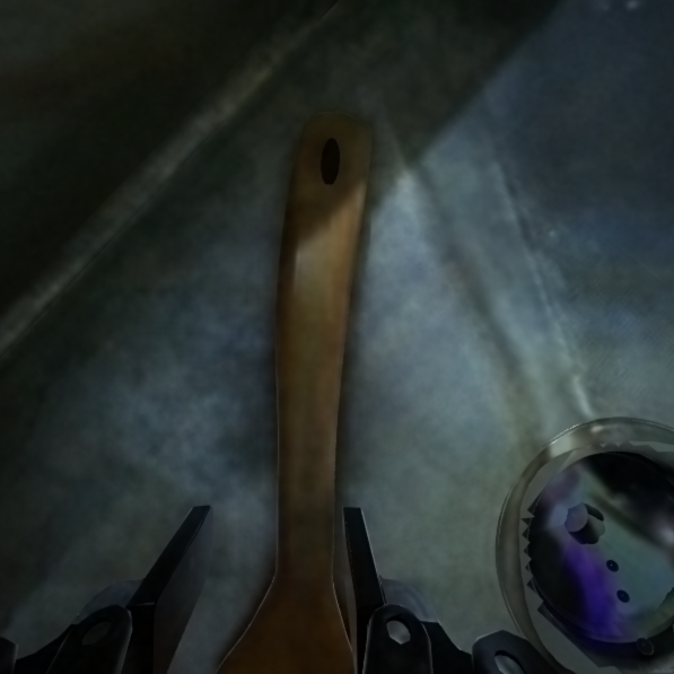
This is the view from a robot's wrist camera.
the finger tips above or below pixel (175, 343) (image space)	Below
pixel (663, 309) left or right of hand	Right
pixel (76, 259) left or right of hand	Left
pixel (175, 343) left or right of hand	Left
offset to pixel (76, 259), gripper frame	Left by 9.5 cm, up by 10.5 cm, forward by 1.6 cm
